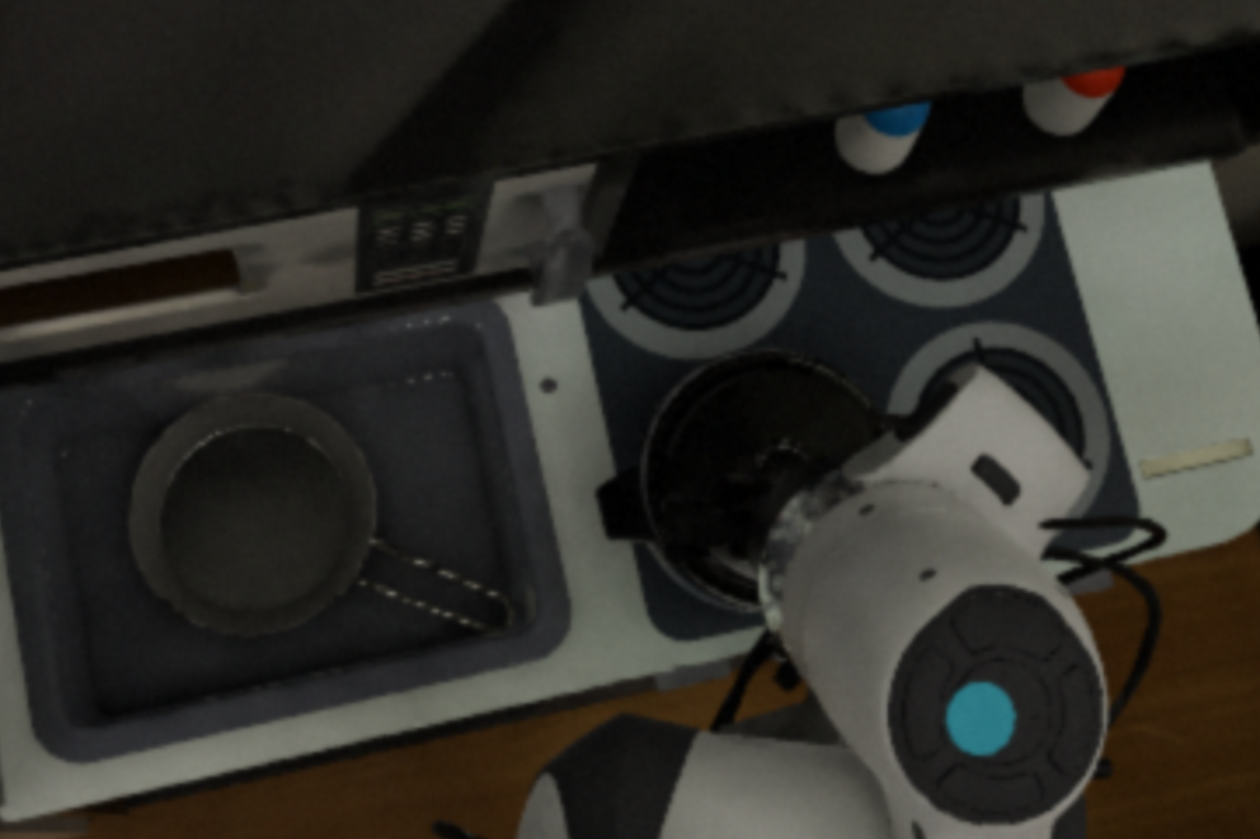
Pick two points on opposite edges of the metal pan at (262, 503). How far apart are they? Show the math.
True size ~ 10.4 cm
Opposite edges: (319, 407), (322, 612)
Apparent size = sqrt((322 - 319)**2 + (612 - 407)**2) = 205 px
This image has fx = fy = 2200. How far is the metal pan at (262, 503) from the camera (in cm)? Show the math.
Distance = focal length * true size / apparent size = 2200 * 10.4 / 205 = 111.6 cm
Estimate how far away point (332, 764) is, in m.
1.55
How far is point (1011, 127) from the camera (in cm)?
96.3
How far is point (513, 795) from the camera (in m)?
1.56
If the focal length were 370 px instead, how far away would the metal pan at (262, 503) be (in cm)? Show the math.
Distance = focal length * true size / apparent size = 370 * 10.4 / 205 = 18.8 cm
